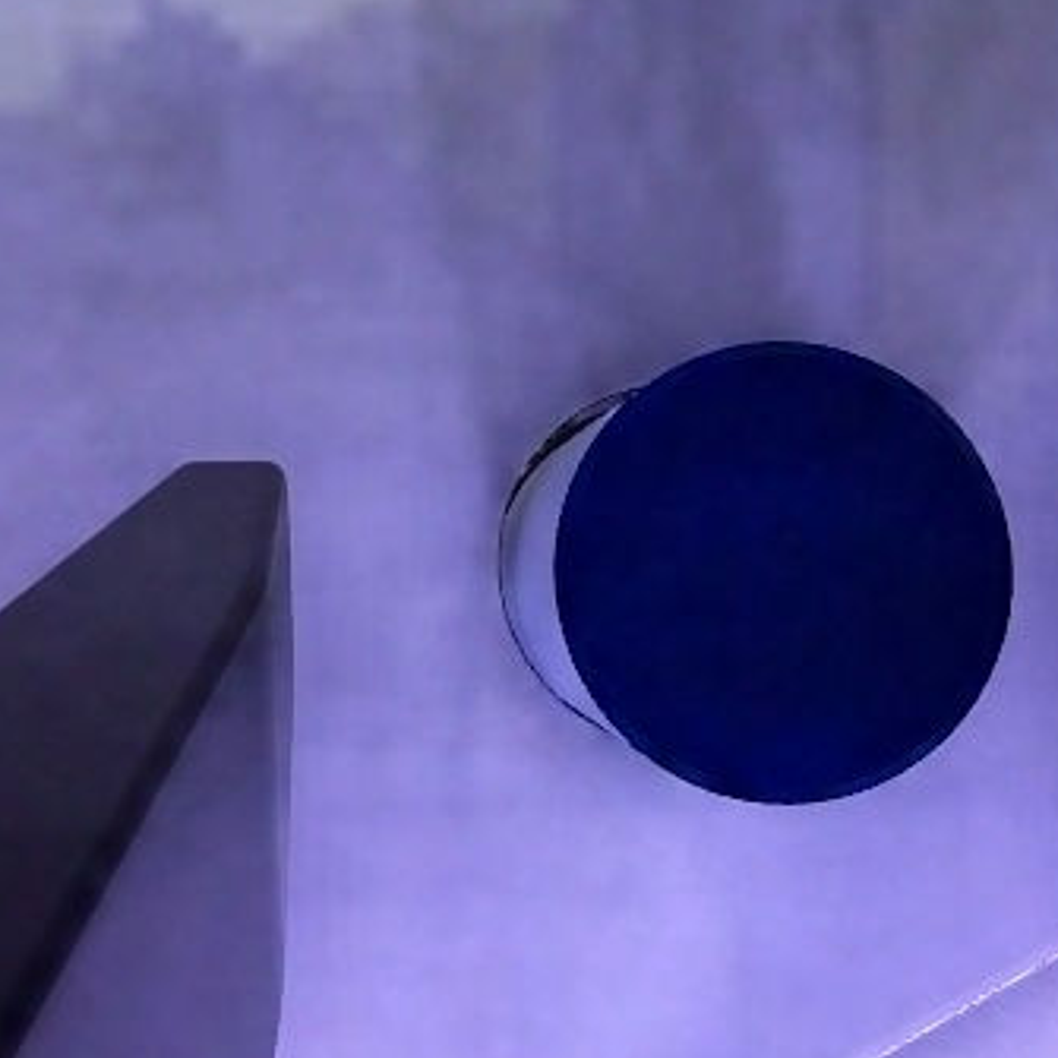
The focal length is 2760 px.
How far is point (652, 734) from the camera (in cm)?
9.4
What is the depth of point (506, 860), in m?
0.128
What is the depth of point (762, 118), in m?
0.133
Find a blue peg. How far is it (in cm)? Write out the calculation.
Location: (705, 544)
Edges: (584, 715), (968, 439)
Size in the image = √((968 − 584)² + (715 − 439)²) = 473 px
Real size ≈ 1.7 cm
Distance from the camera = focal length × real size ÷ size in the image = 2760 × 1.7 ÷ 473 = 9.9 cm
